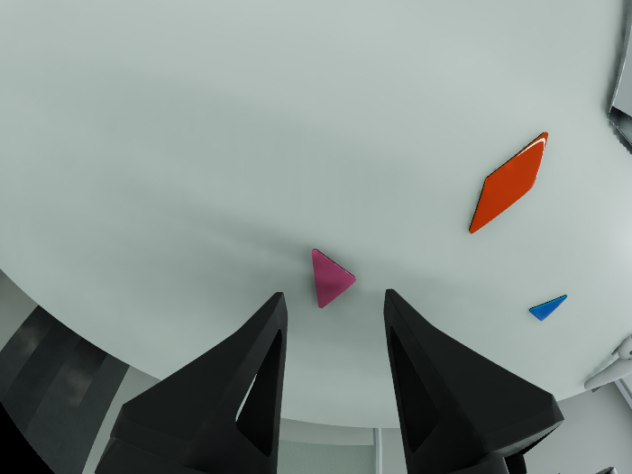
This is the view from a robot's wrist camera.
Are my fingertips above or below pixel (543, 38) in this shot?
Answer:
Below.
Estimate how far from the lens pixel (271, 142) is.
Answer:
10.5cm.
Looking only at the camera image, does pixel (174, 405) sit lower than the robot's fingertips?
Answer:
Yep.
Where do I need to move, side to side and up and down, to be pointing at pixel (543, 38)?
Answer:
9.6cm right, then 11.3cm up.
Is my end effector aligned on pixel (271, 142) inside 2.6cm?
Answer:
Nope.
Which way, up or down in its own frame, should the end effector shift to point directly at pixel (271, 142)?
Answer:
Up.
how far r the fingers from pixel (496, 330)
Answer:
13.7cm.
